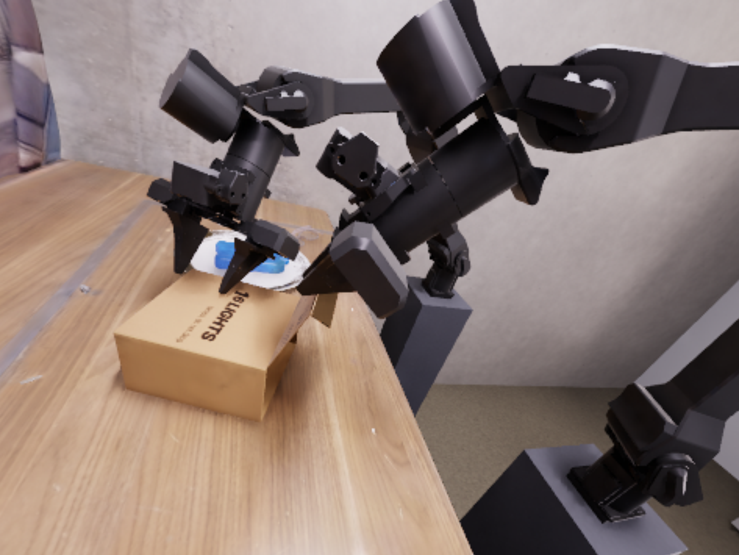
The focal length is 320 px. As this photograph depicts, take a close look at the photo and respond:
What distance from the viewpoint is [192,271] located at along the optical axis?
421 mm

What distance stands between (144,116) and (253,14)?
1.293 feet

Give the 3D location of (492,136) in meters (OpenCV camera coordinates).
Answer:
(0.084, -0.093, 0.238)

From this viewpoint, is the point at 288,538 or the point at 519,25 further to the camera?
the point at 519,25

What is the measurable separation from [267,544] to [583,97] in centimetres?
39.4

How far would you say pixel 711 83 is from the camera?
0.215 metres

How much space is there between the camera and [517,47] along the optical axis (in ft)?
3.555

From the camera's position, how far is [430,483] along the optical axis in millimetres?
332

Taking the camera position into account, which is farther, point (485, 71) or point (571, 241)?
point (571, 241)

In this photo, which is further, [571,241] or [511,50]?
[571,241]

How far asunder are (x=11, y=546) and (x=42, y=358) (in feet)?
0.670

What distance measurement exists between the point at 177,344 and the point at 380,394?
265 millimetres

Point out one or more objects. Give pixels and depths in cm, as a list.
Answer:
- brown cardboard box [199, 363]: 30.2 cm

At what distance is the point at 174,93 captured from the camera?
0.325 m

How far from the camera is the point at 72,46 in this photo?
821mm

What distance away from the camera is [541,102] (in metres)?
0.214

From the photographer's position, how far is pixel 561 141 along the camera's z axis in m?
0.226

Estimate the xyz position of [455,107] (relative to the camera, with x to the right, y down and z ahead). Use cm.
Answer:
(5.6, -10.8, 23.0)
